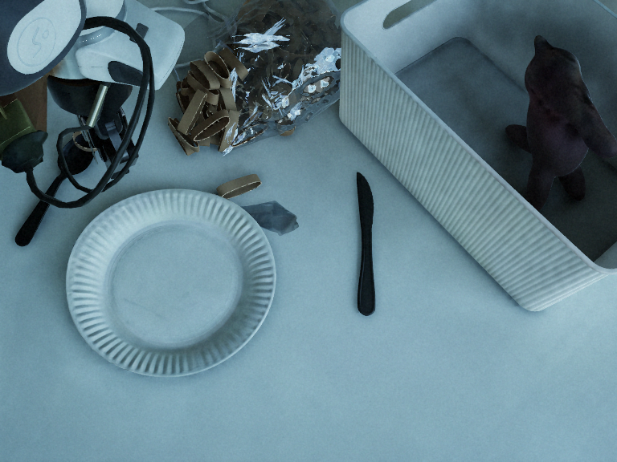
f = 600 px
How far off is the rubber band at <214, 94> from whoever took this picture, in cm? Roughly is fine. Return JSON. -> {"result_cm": 72}
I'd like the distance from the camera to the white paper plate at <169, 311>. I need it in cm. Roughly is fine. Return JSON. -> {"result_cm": 65}
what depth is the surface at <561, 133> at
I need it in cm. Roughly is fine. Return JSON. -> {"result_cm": 67}
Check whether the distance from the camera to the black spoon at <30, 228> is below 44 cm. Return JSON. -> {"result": false}
